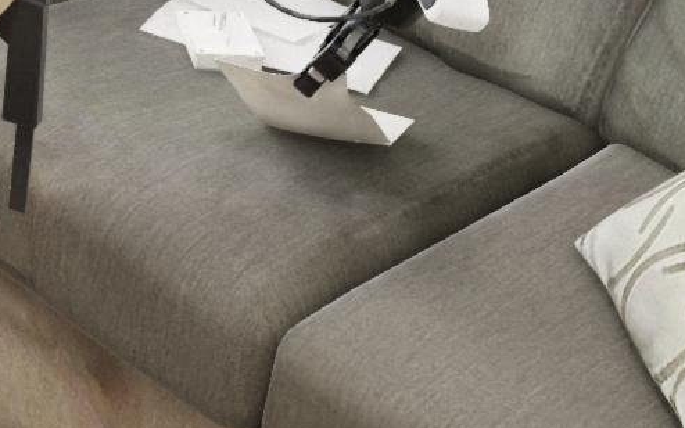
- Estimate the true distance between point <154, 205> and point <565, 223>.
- 44 cm
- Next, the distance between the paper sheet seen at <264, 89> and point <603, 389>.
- 46 cm
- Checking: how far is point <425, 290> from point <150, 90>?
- 42 cm
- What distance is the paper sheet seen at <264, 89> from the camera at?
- 188 cm
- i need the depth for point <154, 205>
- 183 cm
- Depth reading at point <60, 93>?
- 197 cm
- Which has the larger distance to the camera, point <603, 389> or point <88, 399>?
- point <88, 399>
